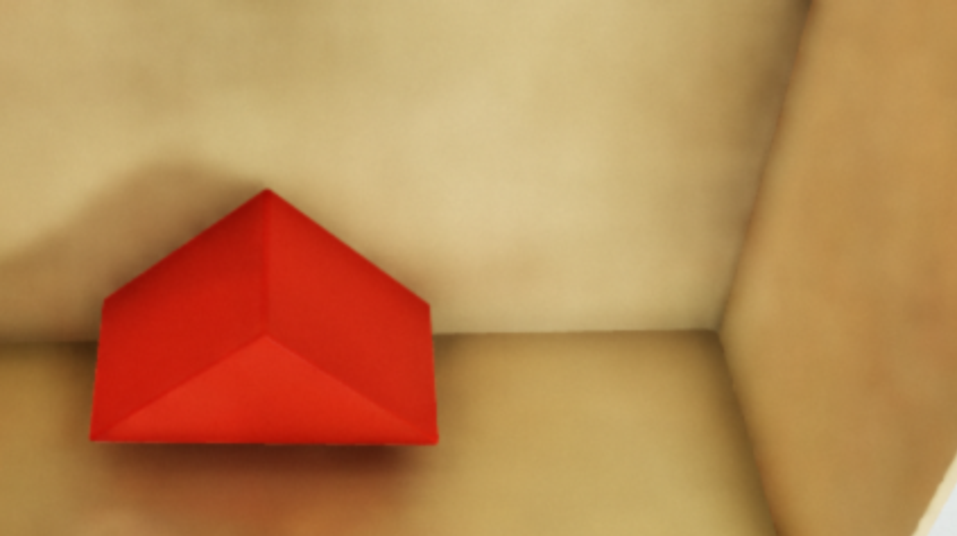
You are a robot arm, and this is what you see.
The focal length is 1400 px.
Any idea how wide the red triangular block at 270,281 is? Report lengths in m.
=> Something like 0.048 metres.
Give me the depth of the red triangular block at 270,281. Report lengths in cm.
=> It's 18.0 centimetres away.
